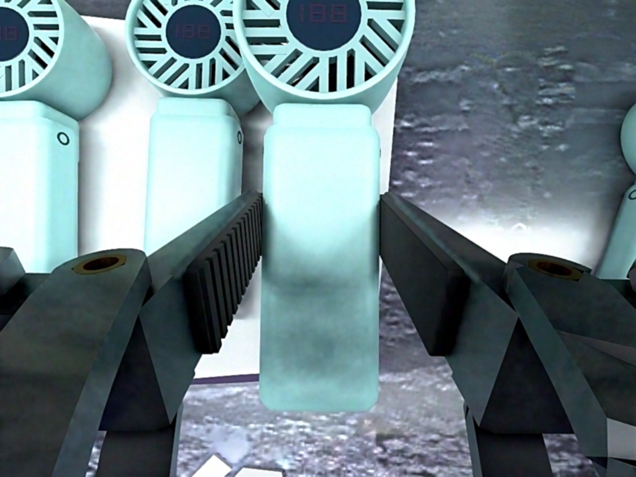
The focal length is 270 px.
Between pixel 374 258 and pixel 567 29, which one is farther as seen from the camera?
pixel 567 29

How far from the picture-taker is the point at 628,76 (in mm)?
170

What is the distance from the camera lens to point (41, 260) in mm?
131

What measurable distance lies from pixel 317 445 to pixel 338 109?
0.558 ft

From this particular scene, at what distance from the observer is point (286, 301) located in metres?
0.09

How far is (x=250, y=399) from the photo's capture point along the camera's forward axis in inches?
5.94

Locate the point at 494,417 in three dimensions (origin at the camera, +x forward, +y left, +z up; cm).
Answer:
(4.2, -2.7, -2.8)

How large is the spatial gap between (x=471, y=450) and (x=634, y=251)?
0.17 metres

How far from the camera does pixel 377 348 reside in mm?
97

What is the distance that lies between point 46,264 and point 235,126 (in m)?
0.12

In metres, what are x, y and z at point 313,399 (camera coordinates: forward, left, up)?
(0.092, 0.002, -0.055)

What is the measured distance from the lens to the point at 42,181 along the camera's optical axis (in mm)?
131

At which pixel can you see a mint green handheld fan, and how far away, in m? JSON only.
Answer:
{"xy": [322, 260], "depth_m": 0.094}

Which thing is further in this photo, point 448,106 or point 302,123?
point 448,106

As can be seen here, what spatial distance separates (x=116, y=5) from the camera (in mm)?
171

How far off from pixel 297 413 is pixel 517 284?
152mm

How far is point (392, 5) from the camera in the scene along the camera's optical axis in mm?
100

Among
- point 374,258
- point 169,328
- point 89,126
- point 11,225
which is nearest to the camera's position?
point 169,328
